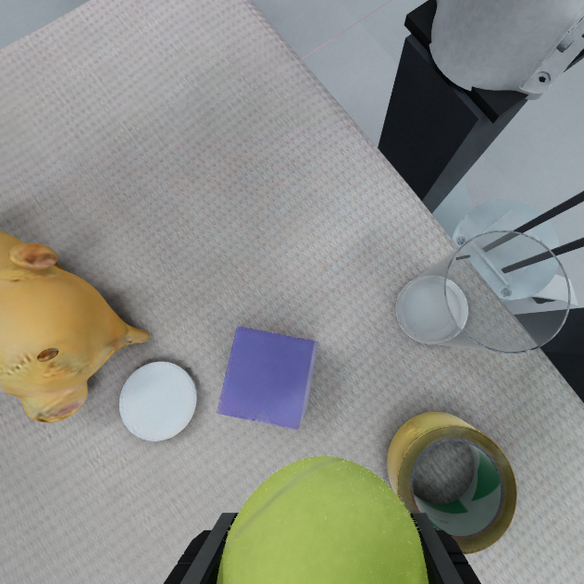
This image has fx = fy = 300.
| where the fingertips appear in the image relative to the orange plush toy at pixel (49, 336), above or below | Below |
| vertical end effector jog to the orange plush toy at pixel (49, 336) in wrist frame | Up: 2.8 inches |
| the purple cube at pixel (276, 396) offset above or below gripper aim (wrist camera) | Up: 0.8 inches |
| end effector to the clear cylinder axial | 5.9 inches |
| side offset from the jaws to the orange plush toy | Left: 8.5 inches |
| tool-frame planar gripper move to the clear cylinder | Right: 5.6 inches, then up: 4.6 inches |
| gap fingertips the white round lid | 10.5 inches |
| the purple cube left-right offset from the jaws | Left: 1.7 inches |
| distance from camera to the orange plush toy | 9.2 inches |
